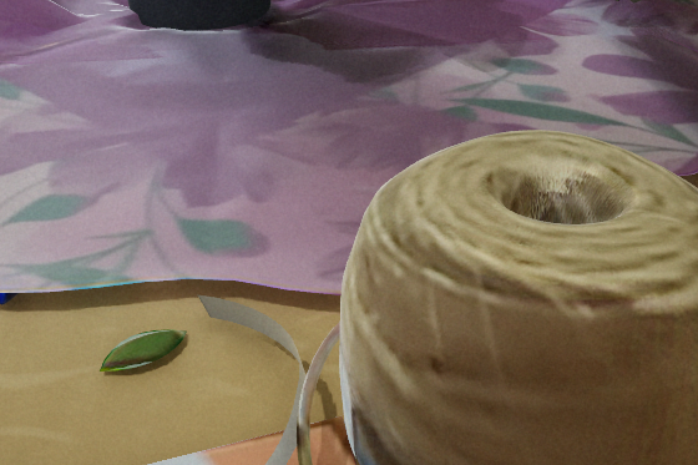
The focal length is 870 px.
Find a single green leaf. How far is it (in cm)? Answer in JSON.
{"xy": [124, 357], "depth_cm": 28.6}
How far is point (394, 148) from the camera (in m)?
0.402
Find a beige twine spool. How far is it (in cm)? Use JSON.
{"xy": [491, 321], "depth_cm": 17.4}
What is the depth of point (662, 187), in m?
0.202
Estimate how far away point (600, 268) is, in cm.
17.2
